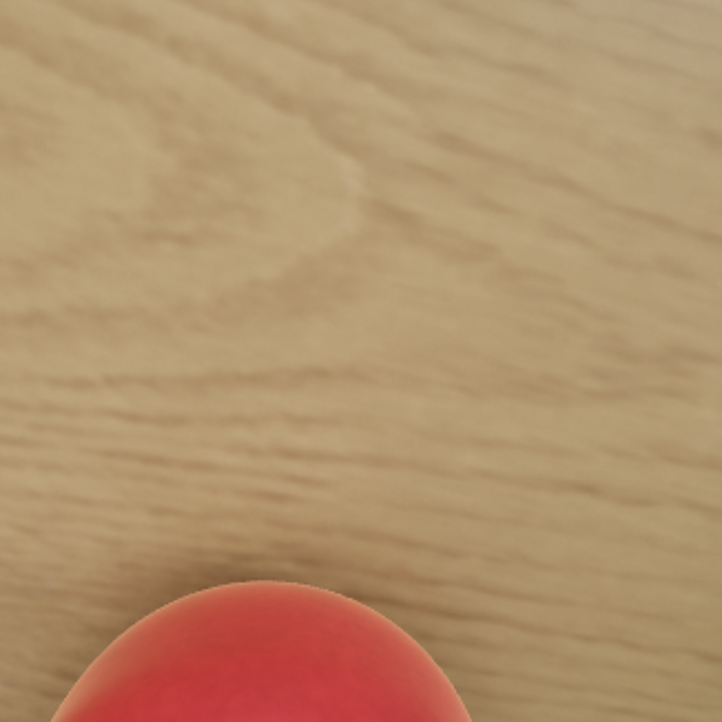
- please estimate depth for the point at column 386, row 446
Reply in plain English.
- Its depth is about 18.1 cm.
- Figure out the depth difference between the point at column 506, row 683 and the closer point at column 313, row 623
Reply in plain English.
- 4.7 cm, approximately.
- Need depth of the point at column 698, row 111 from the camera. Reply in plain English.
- Around 17.1 cm.
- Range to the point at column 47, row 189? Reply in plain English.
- I'd estimate 16.9 cm.
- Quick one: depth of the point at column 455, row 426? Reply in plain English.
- I'd estimate 18.1 cm.
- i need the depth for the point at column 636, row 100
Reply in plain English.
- It's about 17.0 cm away.
